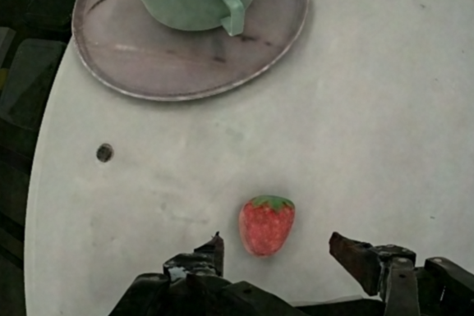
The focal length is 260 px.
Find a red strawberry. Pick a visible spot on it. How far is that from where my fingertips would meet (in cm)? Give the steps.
Where the fingertips would meet: at (275, 238), depth ~ 19.4 cm
Red strawberry: at (262, 221), depth ~ 21.2 cm
Forward = object depth - fingertip depth = 21.2 - 19.4 = 1.8 cm
Right of the fingertips ~ -0.8 cm
Down from the fingertips ~ -1.1 cm
Total distance = sqrt(forward**2 + right**2 + down**2) = sqrt(1.8**2 + (-0.8)**2 + (-1.1)**2) = 2.3 cm
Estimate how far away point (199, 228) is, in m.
0.261
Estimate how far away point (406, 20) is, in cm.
23.2
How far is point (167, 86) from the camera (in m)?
0.241
